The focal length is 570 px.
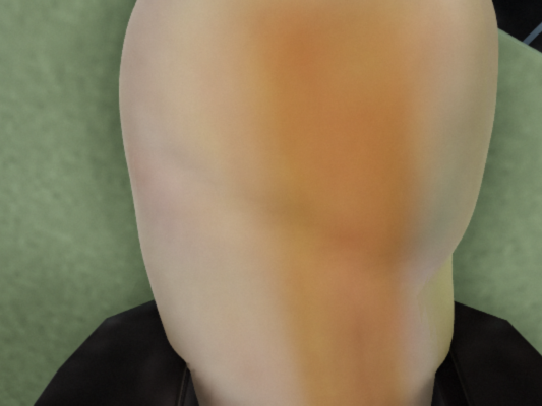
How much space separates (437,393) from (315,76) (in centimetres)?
3.7

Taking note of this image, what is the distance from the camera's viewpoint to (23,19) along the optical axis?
0.077 metres

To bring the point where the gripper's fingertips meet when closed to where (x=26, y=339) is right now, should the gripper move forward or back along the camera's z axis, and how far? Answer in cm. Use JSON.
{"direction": "forward", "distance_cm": 2.0}

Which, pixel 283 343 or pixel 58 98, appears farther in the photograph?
pixel 58 98

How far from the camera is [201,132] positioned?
47 mm

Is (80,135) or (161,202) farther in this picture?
(80,135)

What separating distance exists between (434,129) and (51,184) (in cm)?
6.1

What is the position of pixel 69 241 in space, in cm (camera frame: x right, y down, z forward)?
(-3.1, 0.6, 9.0)

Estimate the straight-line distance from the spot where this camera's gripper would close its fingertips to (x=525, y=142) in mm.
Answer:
43

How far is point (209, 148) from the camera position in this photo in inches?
1.87

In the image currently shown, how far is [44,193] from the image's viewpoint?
0.087 meters

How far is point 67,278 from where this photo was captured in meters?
0.093

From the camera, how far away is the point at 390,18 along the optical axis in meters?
0.043

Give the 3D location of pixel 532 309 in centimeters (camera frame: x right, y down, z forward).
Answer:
(4.2, 1.7, 9.2)

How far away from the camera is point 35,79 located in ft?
0.263

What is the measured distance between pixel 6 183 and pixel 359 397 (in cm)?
6.2

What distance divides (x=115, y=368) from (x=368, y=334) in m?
0.027

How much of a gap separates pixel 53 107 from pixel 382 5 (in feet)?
0.180

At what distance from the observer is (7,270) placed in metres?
0.094

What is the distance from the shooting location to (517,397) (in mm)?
56

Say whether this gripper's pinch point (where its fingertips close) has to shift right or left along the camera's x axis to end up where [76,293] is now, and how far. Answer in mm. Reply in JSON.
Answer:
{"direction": "left", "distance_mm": 37}

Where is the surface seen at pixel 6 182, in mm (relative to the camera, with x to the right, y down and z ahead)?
(-40, -3, 88)

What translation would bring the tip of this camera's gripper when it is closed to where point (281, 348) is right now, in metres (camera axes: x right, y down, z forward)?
(-0.004, -0.008, -0.023)

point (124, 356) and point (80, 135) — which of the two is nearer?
point (124, 356)
